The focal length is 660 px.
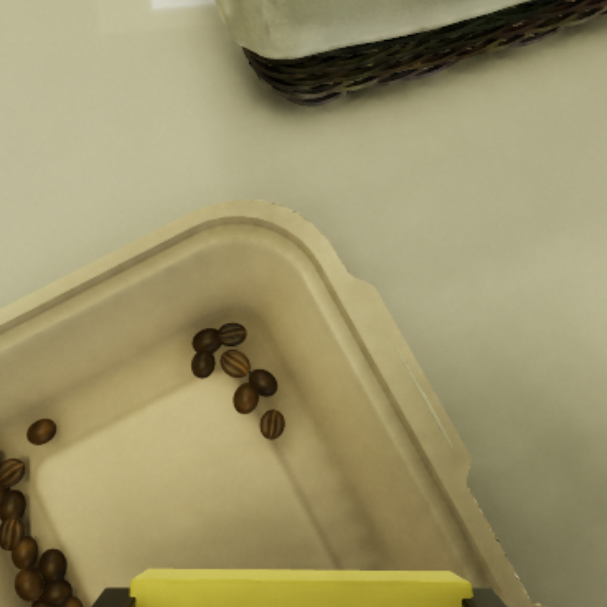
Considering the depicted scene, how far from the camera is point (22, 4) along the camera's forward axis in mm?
247

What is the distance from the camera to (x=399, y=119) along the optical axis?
0.247 m

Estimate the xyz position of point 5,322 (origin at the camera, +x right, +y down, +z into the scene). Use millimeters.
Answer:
(-85, 5, 183)

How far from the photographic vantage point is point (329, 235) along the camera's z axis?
0.239 m

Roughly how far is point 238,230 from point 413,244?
7.4 cm

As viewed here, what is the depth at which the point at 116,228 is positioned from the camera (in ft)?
0.771

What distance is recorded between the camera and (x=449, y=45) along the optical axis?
0.737ft

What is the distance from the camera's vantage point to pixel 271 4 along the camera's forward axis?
16.5 cm

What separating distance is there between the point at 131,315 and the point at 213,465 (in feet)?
0.191

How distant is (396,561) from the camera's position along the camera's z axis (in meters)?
0.214

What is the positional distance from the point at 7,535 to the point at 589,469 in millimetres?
197

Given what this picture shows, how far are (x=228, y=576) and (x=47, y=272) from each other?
151mm

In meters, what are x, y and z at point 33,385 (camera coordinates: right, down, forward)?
(-0.088, 0.026, 0.209)

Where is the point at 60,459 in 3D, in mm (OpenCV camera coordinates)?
(-82, 52, 217)

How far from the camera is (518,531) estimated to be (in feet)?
0.742

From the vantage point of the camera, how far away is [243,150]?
24.2 cm
